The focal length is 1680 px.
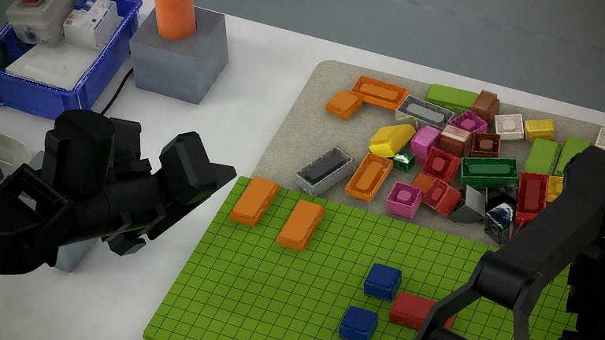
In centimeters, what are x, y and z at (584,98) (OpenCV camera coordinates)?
(53.5, -13.5, 319.0)

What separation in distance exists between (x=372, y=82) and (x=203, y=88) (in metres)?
0.22

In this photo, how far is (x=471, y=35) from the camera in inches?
131.05

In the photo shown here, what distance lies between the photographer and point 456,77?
2.14 m

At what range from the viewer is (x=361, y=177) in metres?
1.94

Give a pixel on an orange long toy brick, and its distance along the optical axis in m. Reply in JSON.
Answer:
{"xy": [387, 94], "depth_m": 2.033}

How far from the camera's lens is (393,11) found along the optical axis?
11.122 ft

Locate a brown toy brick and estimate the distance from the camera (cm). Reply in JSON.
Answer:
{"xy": [488, 104], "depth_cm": 198.6}

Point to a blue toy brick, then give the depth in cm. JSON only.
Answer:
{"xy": [376, 286], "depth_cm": 180.3}

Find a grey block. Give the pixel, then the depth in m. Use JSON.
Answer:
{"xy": [192, 60], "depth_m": 2.071}

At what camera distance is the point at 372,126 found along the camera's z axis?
2.01 m

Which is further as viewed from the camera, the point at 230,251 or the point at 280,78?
the point at 280,78

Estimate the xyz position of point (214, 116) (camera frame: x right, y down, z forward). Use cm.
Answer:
(-11.0, -6.8, 211.0)

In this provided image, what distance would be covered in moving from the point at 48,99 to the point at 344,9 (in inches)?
54.76

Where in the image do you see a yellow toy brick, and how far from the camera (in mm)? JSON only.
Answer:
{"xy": [396, 136], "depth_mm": 1956}

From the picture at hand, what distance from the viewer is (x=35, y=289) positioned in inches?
75.65

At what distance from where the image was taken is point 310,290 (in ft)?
5.99

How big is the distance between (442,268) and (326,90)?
32.5 centimetres

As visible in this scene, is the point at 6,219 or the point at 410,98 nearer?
the point at 6,219

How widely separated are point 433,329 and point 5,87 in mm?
906

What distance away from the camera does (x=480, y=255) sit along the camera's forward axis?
6.078 ft

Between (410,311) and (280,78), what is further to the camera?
(280,78)
